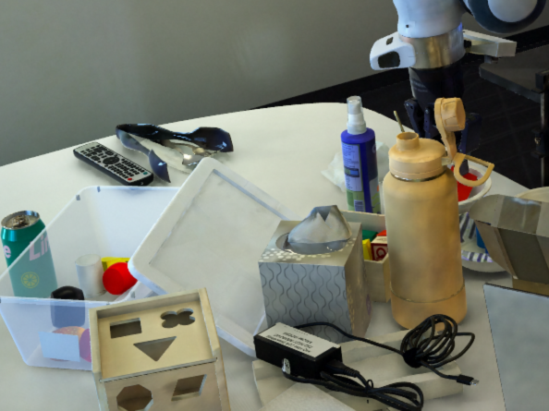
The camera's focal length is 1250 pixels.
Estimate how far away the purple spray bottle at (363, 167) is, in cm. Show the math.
Actual span ≈ 5.0 cm
Edge pixels: (343, 169), (377, 166)
Apparent span = √((377 - 343)² + (169 - 166)²) = 34 px
Depth = focal length · actual span / apparent span = 1250 · 5.0 / 34 = 183.8 cm
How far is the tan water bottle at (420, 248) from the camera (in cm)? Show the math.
Actual span ≈ 8.9 cm
Edge pixels: (388, 251), (460, 245)
Apparent span = √((460 - 388)² + (251 - 245)²) = 72 px
Depth = focal length · actual span / apparent span = 1250 · 8.9 / 72 = 154.5 cm
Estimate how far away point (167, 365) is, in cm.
133.2
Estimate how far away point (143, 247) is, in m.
1.576
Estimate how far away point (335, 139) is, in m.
2.156
